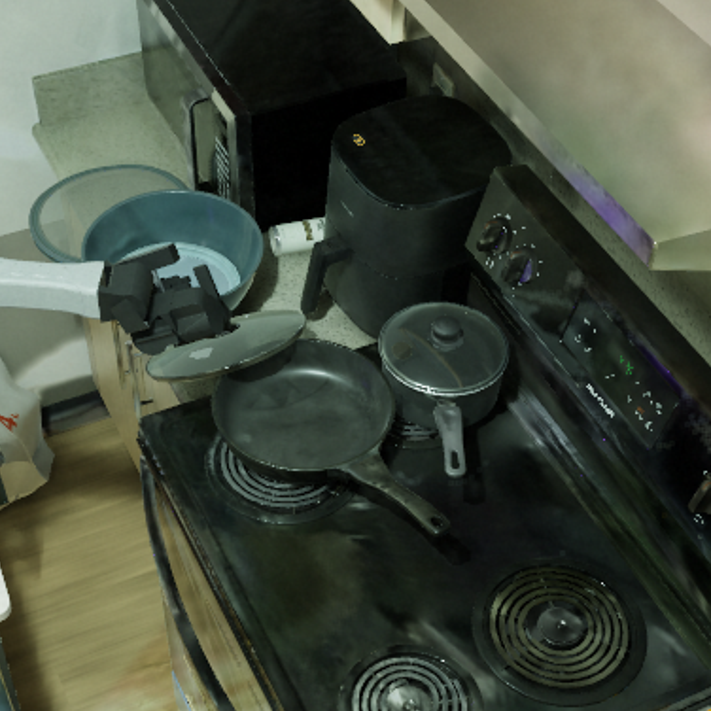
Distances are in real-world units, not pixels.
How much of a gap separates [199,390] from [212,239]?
315 mm

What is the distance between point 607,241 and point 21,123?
1228 mm

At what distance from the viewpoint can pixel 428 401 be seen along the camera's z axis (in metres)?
1.865

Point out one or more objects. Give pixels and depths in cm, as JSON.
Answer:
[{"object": "black air fryer", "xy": [394, 224], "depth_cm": 194.7}]

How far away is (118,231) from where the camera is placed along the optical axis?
2181mm

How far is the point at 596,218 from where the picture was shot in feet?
6.259

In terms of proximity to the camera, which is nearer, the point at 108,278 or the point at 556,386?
the point at 108,278

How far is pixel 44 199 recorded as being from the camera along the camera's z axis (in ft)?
7.678

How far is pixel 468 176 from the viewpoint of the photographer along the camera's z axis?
6.461 feet

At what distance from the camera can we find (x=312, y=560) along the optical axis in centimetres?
175.0

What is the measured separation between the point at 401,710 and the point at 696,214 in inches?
32.35

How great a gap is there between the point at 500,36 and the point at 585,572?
0.832 m

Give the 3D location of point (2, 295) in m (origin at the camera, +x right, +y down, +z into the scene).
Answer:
(-0.473, -0.078, 1.717)

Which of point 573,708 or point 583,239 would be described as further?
point 583,239

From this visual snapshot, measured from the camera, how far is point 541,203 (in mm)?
1865

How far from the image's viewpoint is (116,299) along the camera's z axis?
1702mm

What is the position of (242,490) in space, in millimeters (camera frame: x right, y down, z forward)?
(-163, 196, 1818)
